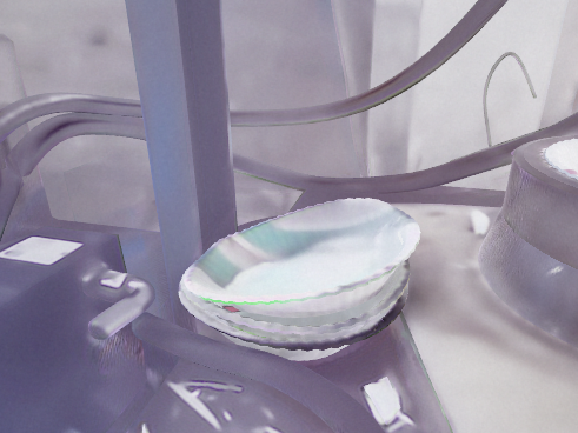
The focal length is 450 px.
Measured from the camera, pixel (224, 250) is 37.2 cm away.
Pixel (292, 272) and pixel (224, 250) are 6.4 cm apart.
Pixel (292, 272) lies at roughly 34.7 cm from the camera.
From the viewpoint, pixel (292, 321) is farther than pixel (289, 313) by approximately 4.5 cm.
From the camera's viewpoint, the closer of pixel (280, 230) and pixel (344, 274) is pixel (344, 274).
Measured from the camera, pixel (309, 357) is 28.3 cm away.
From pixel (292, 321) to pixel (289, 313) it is 4.8 cm.
